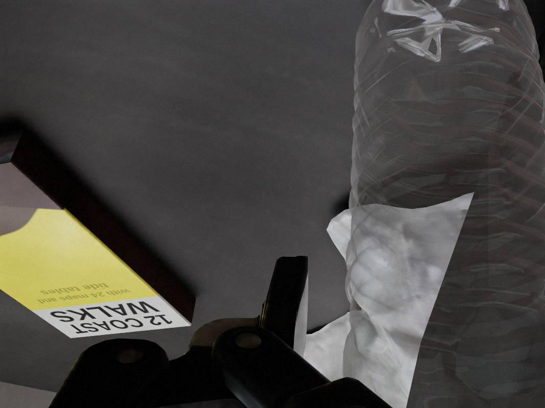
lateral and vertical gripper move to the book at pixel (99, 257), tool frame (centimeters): left: 16.2; down: 7.3
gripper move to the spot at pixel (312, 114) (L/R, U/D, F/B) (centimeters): left: 4.5; up: 1.4; forward: 13.7
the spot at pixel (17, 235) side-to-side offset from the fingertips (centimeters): left: 19.9
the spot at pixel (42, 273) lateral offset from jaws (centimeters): left: 20.1
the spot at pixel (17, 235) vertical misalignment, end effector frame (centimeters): down: 5.7
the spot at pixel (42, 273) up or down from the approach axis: down
